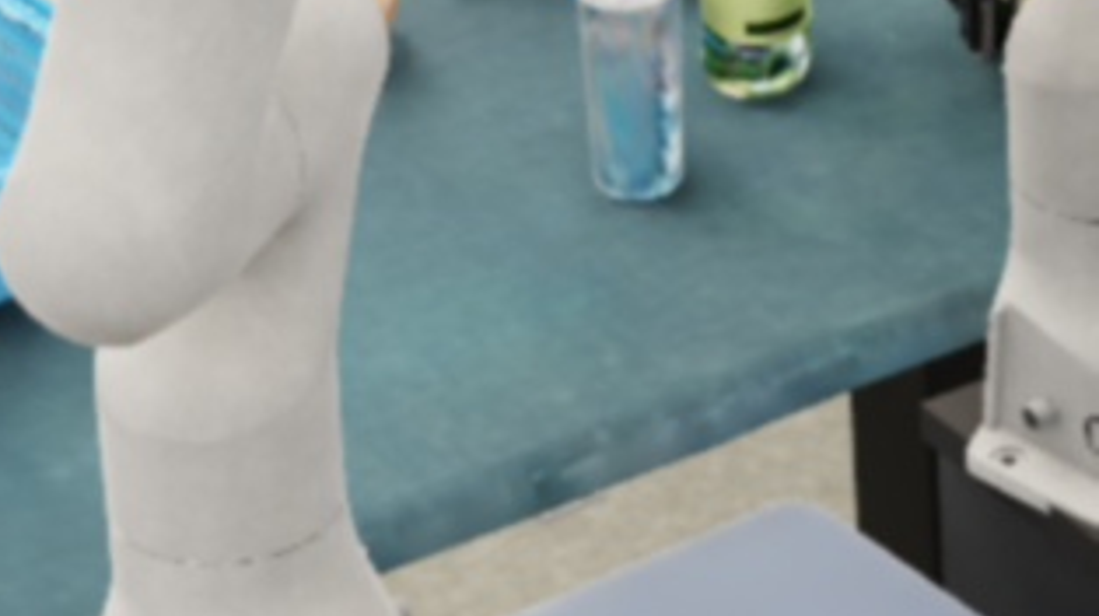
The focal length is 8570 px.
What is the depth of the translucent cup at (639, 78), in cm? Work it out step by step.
True span ≈ 5.0 cm
Edge pixels: (585, 78), (682, 78)
Apparent span = 682 - 585 = 97 px
Distance from the camera = focal length * true span / apparent span = 8570 * 5.0 / 97 = 441.8 cm
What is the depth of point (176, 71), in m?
3.749
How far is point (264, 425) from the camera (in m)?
3.870
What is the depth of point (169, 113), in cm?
375.0
